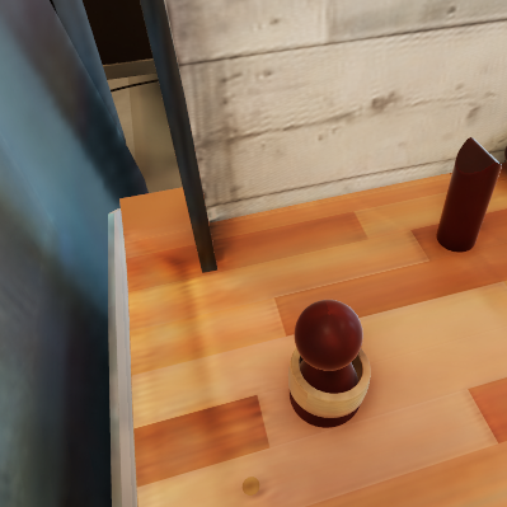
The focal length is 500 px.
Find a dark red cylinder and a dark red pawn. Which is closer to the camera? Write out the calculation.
Dark red cylinder: pixel (477, 163), depth: about 29.1 cm
Dark red pawn: pixel (323, 320), depth: about 21.3 cm
Compare the depths: 21.3 < 29.1
Closer to the camera: dark red pawn
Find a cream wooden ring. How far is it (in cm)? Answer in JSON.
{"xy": [313, 400], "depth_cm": 23.6}
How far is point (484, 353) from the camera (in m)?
0.28
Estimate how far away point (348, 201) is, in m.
0.37
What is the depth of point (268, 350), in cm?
28.4
